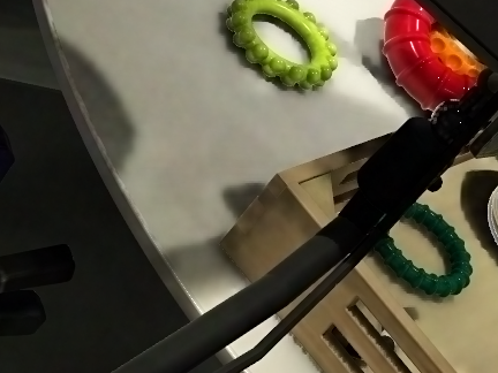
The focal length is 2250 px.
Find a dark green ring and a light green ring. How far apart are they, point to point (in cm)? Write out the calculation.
Dark green ring: at (432, 222), depth ≈ 118.4 cm
Light green ring: at (311, 35), depth ≈ 124.9 cm
Gap across the image ≈ 11.8 cm
Depth gap = 124.9 - 118.4 = 6.5 cm
Straight-line distance = sqrt(gap across the image^2 + depth gap^2) = sqrt(11.8^2 + 6.5^2) = 13.5 cm
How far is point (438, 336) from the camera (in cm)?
113.0
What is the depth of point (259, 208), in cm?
106.5
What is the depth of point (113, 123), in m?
1.11
